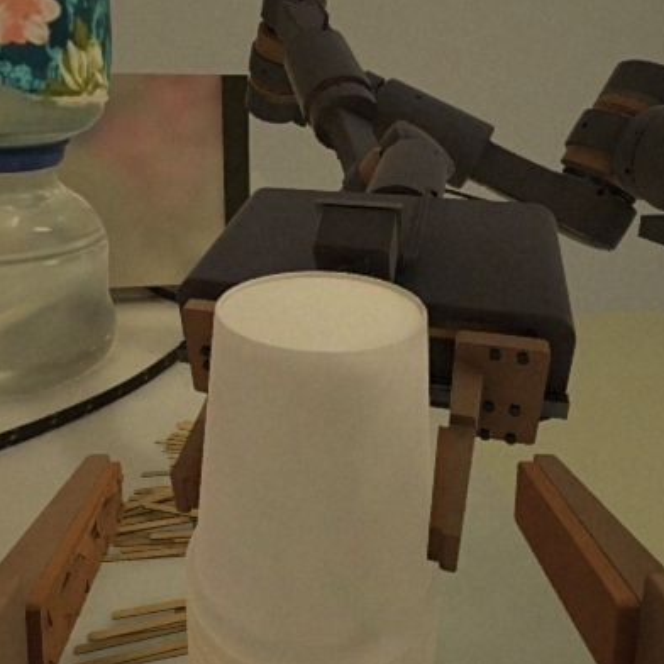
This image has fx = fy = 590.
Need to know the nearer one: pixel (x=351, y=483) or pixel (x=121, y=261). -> pixel (x=351, y=483)
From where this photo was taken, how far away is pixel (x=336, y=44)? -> roughly 477 millimeters
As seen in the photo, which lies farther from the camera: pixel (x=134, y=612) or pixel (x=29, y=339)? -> pixel (x=29, y=339)
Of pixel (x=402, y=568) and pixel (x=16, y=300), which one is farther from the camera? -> pixel (x=16, y=300)
